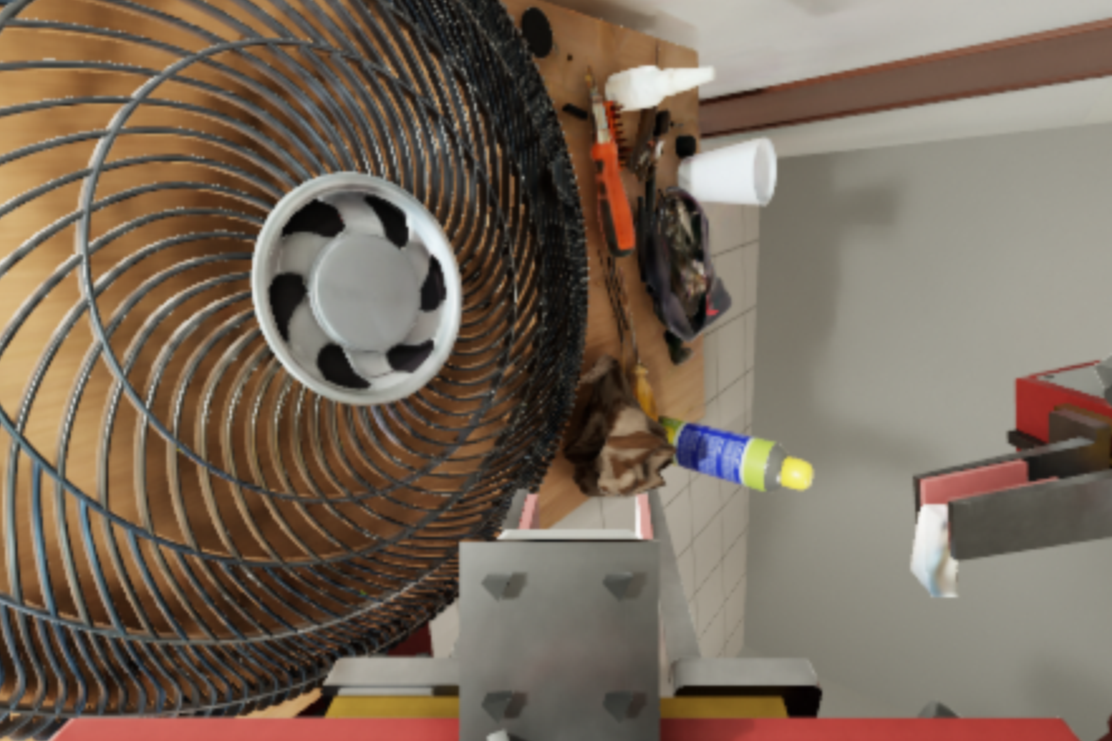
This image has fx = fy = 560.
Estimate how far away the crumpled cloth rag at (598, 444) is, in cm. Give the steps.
True size ~ 10.1 cm
Opposite edges: (571, 463), (645, 412)
Apparent size = sqrt((645 - 571)**2 + (463 - 412)**2) = 90 px
Depth = focal length * true size / apparent size = 560 * 10.1 / 90 = 62.8 cm
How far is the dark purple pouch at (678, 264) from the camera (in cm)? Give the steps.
True size ~ 24.0 cm
Opposite edges: (650, 166), (699, 335)
Apparent size = sqrt((699 - 650)**2 + (335 - 166)**2) = 176 px
Depth = focal length * true size / apparent size = 560 * 24.0 / 176 = 76.4 cm
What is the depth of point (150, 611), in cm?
34.2
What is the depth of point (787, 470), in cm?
69.8
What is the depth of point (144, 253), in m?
0.227
